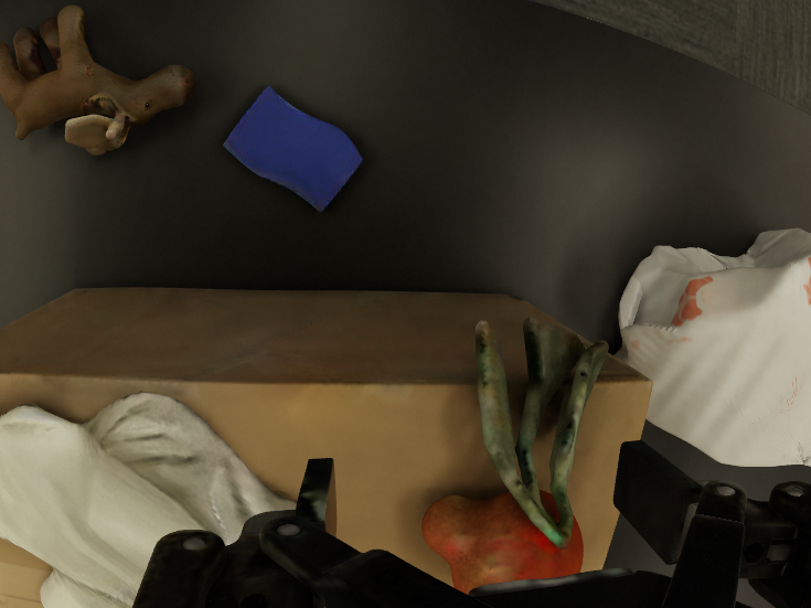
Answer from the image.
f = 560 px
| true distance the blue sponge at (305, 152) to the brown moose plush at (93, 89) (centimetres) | 20.6 |
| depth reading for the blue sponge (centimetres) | 49.1 |
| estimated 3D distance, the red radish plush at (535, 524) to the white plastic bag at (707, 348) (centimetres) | 28.8 |
